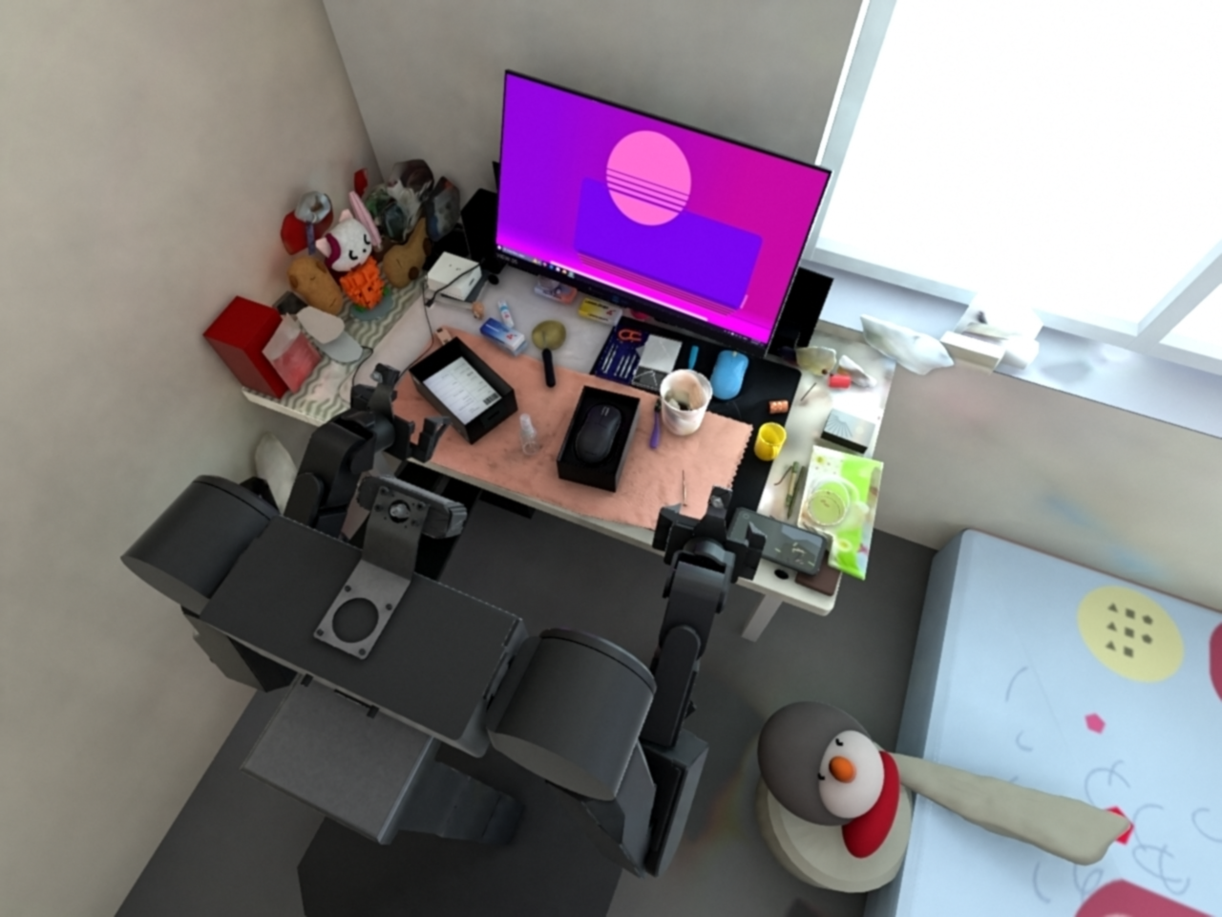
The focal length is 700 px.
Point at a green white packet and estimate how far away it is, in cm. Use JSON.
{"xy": [837, 470], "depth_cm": 127.0}
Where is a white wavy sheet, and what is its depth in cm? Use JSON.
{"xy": [876, 332], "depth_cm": 138.0}
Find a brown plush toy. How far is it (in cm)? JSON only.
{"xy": [304, 270], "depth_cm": 136.0}
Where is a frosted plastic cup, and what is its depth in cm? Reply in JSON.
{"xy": [691, 399], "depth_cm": 131.8}
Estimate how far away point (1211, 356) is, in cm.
134.6
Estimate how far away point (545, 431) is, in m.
1.342
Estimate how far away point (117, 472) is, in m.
1.195
